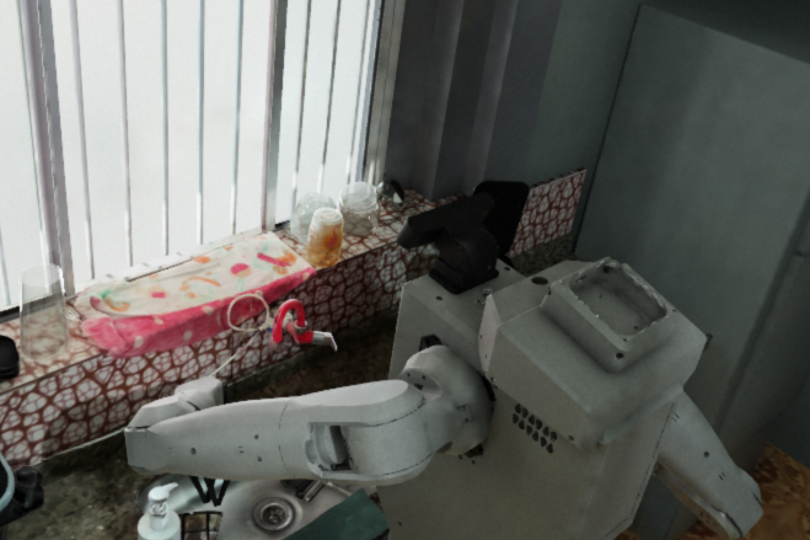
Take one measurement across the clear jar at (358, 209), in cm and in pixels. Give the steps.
Real size: about 14.3 cm
Edge pixels: (358, 182), (358, 237)
Size in the image = 237 - 182 = 55 px
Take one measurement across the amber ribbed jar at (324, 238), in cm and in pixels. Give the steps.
Real size: about 14.5 cm
Edge pixels: (321, 266), (328, 208)
Size in the image = sqrt((328 - 321)^2 + (266 - 208)^2) = 58 px
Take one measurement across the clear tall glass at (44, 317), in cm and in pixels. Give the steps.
Real size: about 19.7 cm
Edge pixels: (44, 263), (44, 360)
Size in the image = 360 - 263 = 97 px
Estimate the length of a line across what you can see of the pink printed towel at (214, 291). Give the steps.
Real size: about 53.4 cm
Edge pixels: (83, 333), (307, 263)
Size in the image = sqrt((307 - 83)^2 + (333 - 263)^2) = 235 px
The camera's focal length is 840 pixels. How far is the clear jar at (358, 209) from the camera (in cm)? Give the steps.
Distance from the camera = focal length * real size / size in the image = 840 * 14.3 / 55 = 218.4 cm
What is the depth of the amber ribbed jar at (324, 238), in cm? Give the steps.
Distance from the camera = focal length * real size / size in the image = 840 * 14.5 / 58 = 210.0 cm
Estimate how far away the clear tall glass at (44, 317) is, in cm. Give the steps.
Distance from the camera = focal length * real size / size in the image = 840 * 19.7 / 97 = 170.6 cm
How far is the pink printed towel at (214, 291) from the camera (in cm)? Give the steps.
Distance from the camera = focal length * real size / size in the image = 840 * 53.4 / 235 = 190.9 cm
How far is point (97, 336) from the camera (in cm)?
173.1
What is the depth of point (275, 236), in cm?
209.1
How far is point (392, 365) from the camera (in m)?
1.33
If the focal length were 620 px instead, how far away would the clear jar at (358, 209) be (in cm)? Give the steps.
Distance from the camera = focal length * real size / size in the image = 620 * 14.3 / 55 = 161.2 cm
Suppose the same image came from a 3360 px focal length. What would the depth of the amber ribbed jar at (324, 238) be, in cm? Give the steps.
Distance from the camera = focal length * real size / size in the image = 3360 * 14.5 / 58 = 840.0 cm
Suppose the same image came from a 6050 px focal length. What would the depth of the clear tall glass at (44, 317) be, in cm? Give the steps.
Distance from the camera = focal length * real size / size in the image = 6050 * 19.7 / 97 = 1228.7 cm
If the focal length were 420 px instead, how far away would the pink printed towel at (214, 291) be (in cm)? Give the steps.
Distance from the camera = focal length * real size / size in the image = 420 * 53.4 / 235 = 95.4 cm
